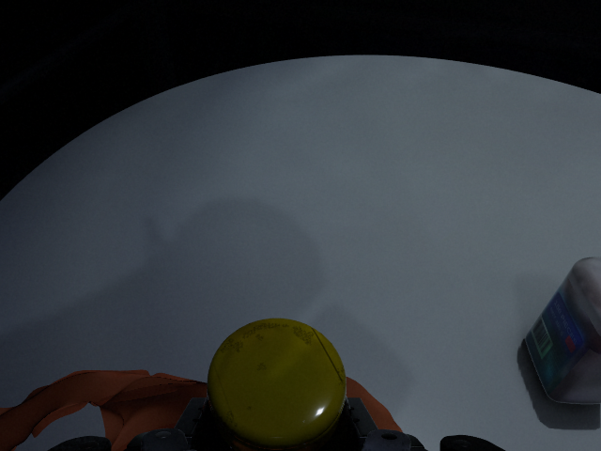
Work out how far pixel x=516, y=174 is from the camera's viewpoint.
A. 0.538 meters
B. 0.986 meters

A.

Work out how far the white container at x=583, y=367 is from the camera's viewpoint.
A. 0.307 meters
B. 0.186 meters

A.

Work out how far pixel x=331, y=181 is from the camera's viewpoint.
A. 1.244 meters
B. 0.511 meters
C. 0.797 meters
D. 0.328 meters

B.

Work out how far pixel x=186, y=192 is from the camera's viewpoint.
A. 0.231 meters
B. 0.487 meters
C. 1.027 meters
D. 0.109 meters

B.

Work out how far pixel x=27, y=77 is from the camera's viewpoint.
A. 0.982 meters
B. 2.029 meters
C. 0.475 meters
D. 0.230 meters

A.

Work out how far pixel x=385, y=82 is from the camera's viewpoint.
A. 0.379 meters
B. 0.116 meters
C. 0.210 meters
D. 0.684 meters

D.

